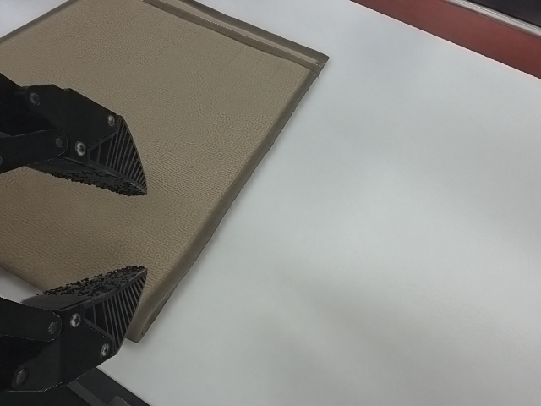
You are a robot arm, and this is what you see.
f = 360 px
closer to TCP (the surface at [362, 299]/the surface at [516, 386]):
surface at [362, 299]
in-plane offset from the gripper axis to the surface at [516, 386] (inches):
10 right, 5 down
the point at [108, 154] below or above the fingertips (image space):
above
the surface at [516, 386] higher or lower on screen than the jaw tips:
lower
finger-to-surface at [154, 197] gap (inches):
5
